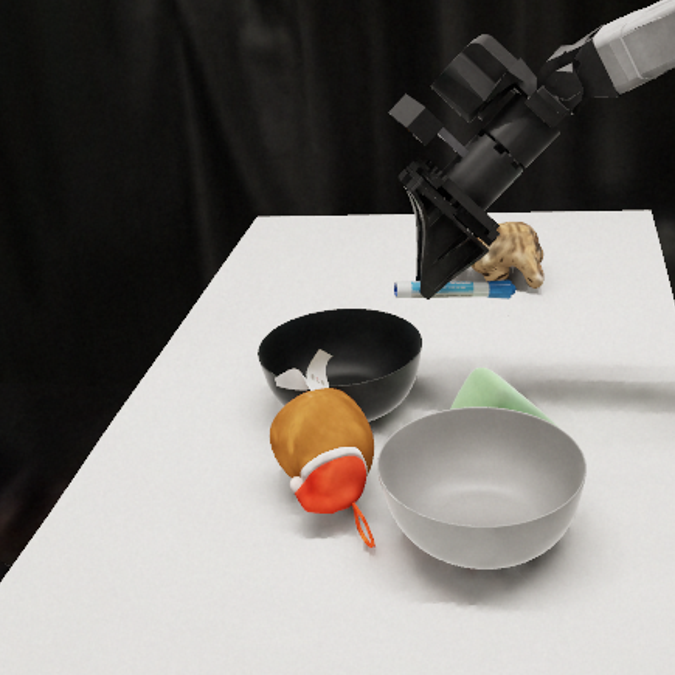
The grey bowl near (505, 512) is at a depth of 0.92 meters.
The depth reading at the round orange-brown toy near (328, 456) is 0.91 meters.
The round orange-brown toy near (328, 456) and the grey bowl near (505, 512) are 0.16 meters apart.
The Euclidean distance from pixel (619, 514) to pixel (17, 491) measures 1.18 meters.
